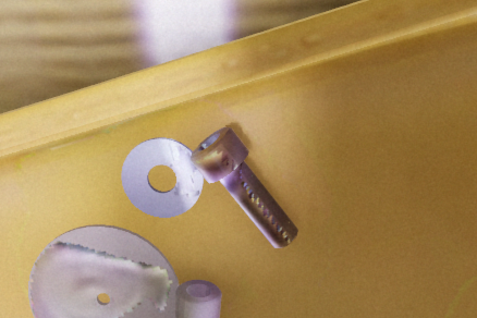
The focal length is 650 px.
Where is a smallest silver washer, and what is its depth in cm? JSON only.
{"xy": [164, 206], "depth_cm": 13.3}
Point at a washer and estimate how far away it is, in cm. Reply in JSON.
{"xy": [80, 271], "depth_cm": 14.0}
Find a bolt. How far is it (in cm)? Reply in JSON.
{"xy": [204, 313], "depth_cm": 13.2}
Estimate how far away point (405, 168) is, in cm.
12.8
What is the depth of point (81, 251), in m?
0.14
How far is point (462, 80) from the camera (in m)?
0.12
